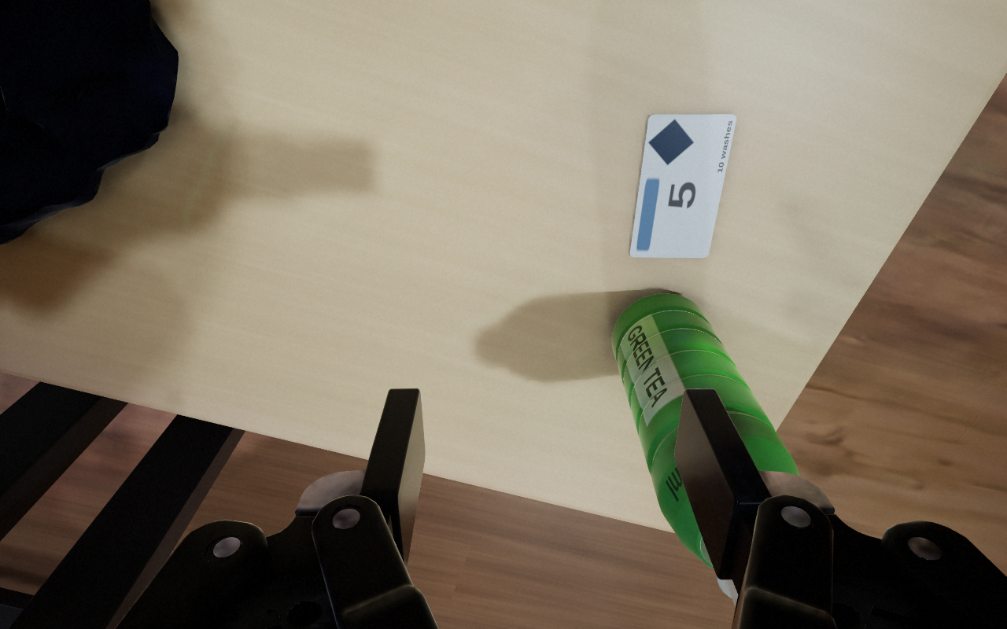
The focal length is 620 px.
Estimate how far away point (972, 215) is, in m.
0.832
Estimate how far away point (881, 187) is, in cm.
36.4
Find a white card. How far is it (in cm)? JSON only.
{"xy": [691, 185], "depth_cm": 36.2}
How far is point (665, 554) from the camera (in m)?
1.131
